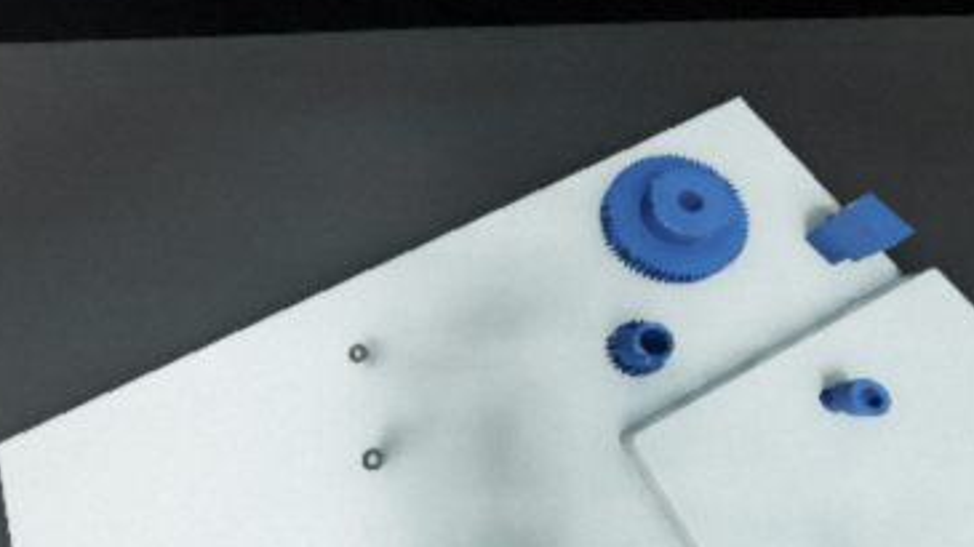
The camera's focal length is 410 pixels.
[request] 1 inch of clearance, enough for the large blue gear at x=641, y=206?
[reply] No
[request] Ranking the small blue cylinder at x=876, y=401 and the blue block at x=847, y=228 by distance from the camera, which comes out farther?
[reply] The blue block
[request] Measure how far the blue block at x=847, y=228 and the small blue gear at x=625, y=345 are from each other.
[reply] About 4.2 inches
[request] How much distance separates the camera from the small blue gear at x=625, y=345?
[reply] About 6.5 inches
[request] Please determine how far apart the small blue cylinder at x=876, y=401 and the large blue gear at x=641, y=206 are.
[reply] About 4.2 inches
